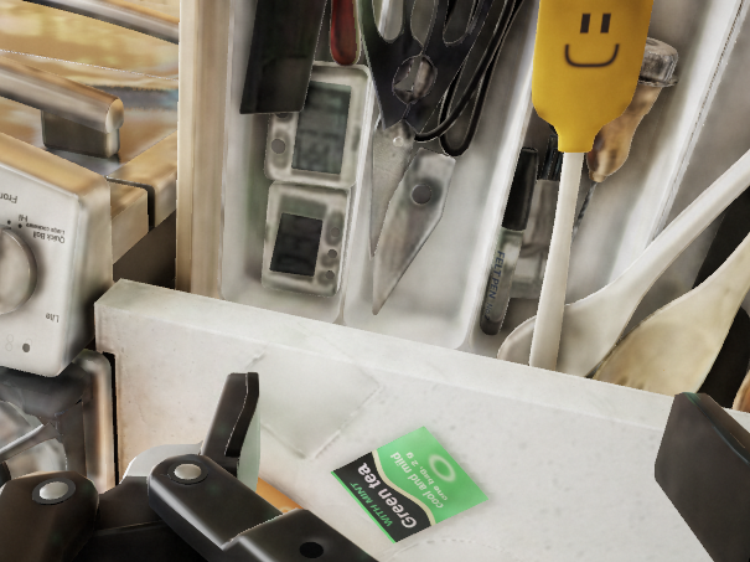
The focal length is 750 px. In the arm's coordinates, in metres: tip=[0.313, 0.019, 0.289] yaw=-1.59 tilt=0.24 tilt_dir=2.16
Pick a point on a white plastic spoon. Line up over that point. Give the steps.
White plastic spoon: at (593, 338)
Going straight down, the gripper lands at: (492, 80)
Error right in the image ~ 0.092 m
Error up in the image ~ -0.152 m
Image right, in the arm's axes = (cos(yaw), sin(yaw)) = (cos(-1.59), sin(-1.59)) = (-0.019, -1.000)
Image up, in the arm's axes = (-sin(yaw), cos(yaw)) = (1.000, -0.019)
Move = error right * image right + error up * image up = 0.092 * (-0.019, -1.000) + (-0.152) * (1.000, -0.019) = (-0.154, -0.089) m
Goal = tip + move = (0.313, 0.019) + (-0.154, -0.089) = (0.159, -0.070) m
Length of the move = sqrt((-0.154)**2 + (-0.089)**2) = 0.178 m
Lined up before moving (within 0.02 m)? 0.178 >= 0.02, so no
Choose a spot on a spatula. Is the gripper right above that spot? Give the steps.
Spatula: at (567, 71)
Going straight down, the gripper lands at: (492, 80)
Error right in the image ~ 0.041 m
Error up in the image ~ 0.017 m
Image right, in the arm's axes = (cos(yaw), sin(yaw)) = (cos(-1.59), sin(-1.59)) = (-0.019, -1.000)
Image up, in the arm's axes = (-sin(yaw), cos(yaw)) = (1.000, -0.019)
Move = error right * image right + error up * image up = 0.041 * (-0.019, -1.000) + 0.017 * (1.000, -0.019) = (0.016, -0.041) m
Goal = tip + move = (0.313, 0.019) + (0.016, -0.041) = (0.329, -0.022) m
Length of the move = sqrt(0.016**2 + (-0.041)**2) = 0.044 m
Lined up (within 0.02 m)? 0.044 >= 0.02, so no
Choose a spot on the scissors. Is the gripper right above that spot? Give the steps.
Scissors: at (404, 199)
Going straight down, the gripper lands at: (492, 80)
Error right in the image ~ -0.045 m
Error up in the image ~ -0.071 m
Image right, in the arm's axes = (cos(yaw), sin(yaw)) = (cos(-1.59), sin(-1.59)) = (-0.019, -1.000)
Image up, in the arm's axes = (-sin(yaw), cos(yaw)) = (1.000, -0.019)
Move = error right * image right + error up * image up = -0.045 * (-0.019, -1.000) + (-0.071) * (1.000, -0.019) = (-0.070, 0.046) m
Goal = tip + move = (0.313, 0.019) + (-0.070, 0.046) = (0.243, 0.065) m
Length of the move = sqrt((-0.070)**2 + 0.046**2) = 0.084 m
Lined up (within 0.02 m)? 0.084 >= 0.02, so no
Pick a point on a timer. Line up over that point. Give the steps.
Timer: at (315, 222)
Going straight down, the gripper lands at: (492, 80)
Error right in the image ~ -0.109 m
Error up in the image ~ -0.104 m
Image right, in the arm's axes = (cos(yaw), sin(yaw)) = (cos(-1.59), sin(-1.59)) = (-0.019, -1.000)
Image up, in the arm's axes = (-sin(yaw), cos(yaw)) = (1.000, -0.019)
Move = error right * image right + error up * image up = -0.109 * (-0.019, -1.000) + (-0.104) * (1.000, -0.019) = (-0.102, 0.111) m
Goal = tip + move = (0.313, 0.019) + (-0.102, 0.111) = (0.211, 0.130) m
Length of the move = sqrt((-0.102)**2 + 0.111**2) = 0.151 m
Lined up before moving (within 0.02 m)? 0.151 >= 0.02, so no
